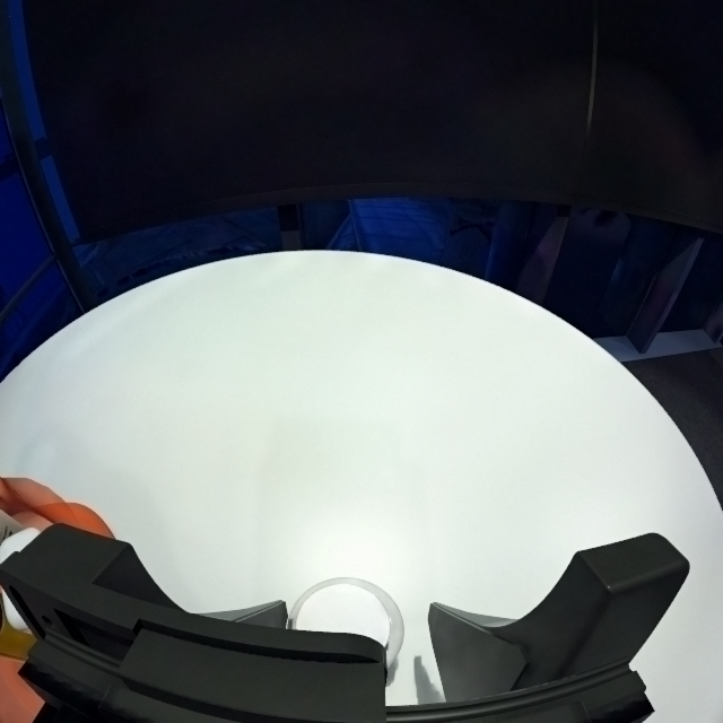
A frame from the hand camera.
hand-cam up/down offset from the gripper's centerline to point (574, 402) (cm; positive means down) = -2.3
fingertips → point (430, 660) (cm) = 10.4
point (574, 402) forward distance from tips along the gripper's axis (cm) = 20.5
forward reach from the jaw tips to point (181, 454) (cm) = 15.4
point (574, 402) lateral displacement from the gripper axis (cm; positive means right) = +21.4
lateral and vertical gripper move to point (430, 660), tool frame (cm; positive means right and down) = (+4.5, +8.9)
